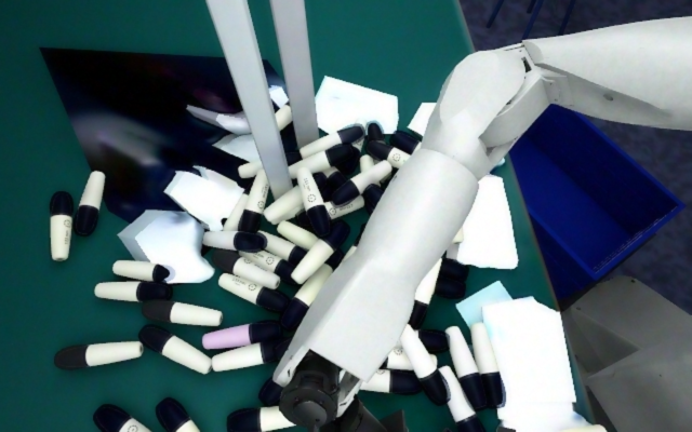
### Report the point-to-point distance between the point at (188,181) and the point at (457,95). Give it in centimetres. Roughly is fine. Tell me briefly.
It's about 60 cm.

### How far from the camera would you say the point at (454,383) is in centimetres? Roughly is fine. Tell me briefly.
About 76 cm.

### Range to the point at (211,22) in centimetres? Roughly is fine. Tell me briefly.
Estimated at 115 cm.

### whats closer to the camera the point at (51,71) or the point at (498,237)
Tell me briefly.
The point at (498,237) is nearer.

### Work out how far the point at (454,383) is from the point at (211,22). Give it in centimetres. Roughly is fine. Tell me briefly.
Best guess: 101 cm.

### Depth reading at the point at (257,253) in centimetres? Roughly is fine. Tell me briefly.
Looks like 86 cm.

